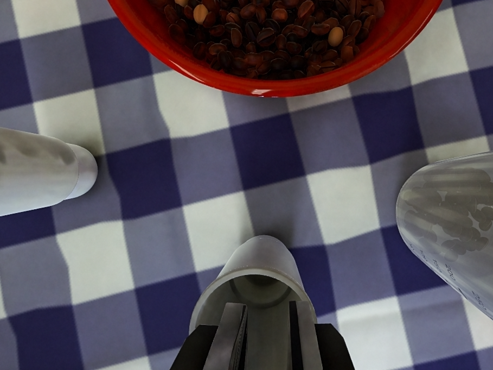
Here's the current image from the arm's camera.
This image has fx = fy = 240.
[request] To grab the red bowl seen at (x=407, y=17), do I steer left or right?
[reply] right
[request] To grab the point at (x=400, y=296), do I steer left or right?
[reply] right
[request] To grab the point at (x=379, y=198), do I steer left or right?
[reply] right
[request] What's the approach distance from the fingertips to the red bowl seen at (x=407, y=17)? Answer in metres.
[reply] 0.031
